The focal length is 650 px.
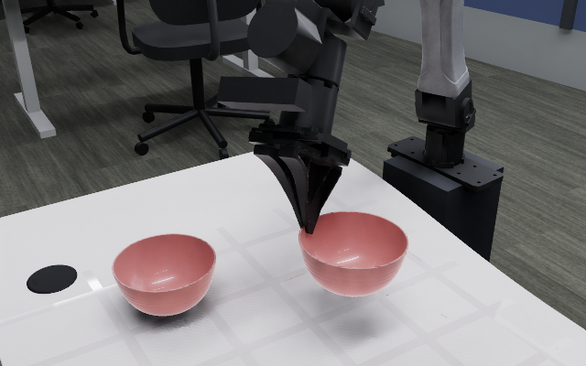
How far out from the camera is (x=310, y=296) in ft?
2.540

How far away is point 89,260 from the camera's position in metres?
0.848

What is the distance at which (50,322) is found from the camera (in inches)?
29.06

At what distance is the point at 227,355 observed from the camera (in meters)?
0.688

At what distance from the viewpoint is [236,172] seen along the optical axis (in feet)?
3.505

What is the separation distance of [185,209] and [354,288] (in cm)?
38.4

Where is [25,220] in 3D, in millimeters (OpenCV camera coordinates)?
(-385, 55, 938)

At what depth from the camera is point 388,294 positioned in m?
0.777

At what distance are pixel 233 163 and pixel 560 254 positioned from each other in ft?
4.582

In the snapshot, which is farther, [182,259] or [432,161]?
[432,161]

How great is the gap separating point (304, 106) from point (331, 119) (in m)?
0.086

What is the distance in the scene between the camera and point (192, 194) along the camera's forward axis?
3.292 feet

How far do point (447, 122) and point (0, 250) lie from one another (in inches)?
26.32

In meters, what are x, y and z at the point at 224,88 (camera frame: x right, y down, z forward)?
(-0.066, -0.092, 0.630)

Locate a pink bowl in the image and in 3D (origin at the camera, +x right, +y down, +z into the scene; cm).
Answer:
[342, 255], at (5.7, 8.3, 74.4)

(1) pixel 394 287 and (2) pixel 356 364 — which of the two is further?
(1) pixel 394 287

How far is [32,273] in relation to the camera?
0.824m

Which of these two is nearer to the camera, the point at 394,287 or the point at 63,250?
the point at 394,287
